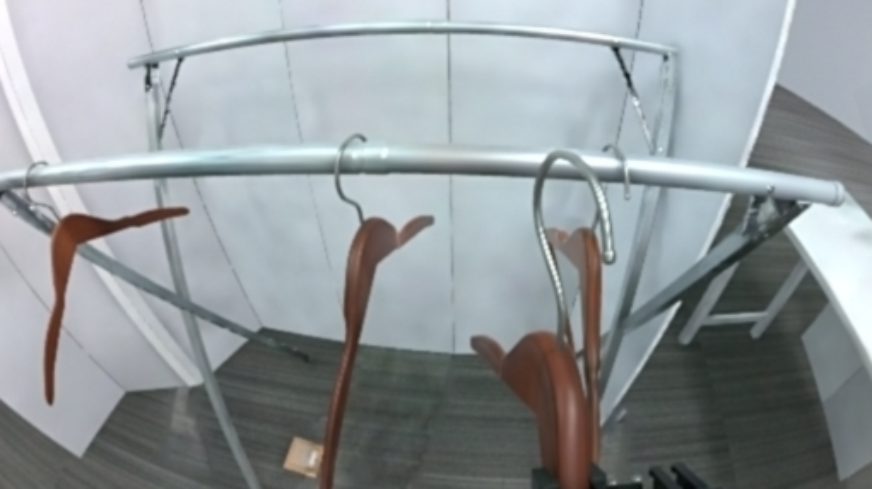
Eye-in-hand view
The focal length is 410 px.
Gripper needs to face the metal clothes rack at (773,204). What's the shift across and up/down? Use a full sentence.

To aim the arm at the metal clothes rack at (773,204), jog it 25.9 cm right and 16.5 cm up.

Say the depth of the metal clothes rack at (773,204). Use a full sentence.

The metal clothes rack at (773,204) lies at roughly 31.1 cm from the camera.

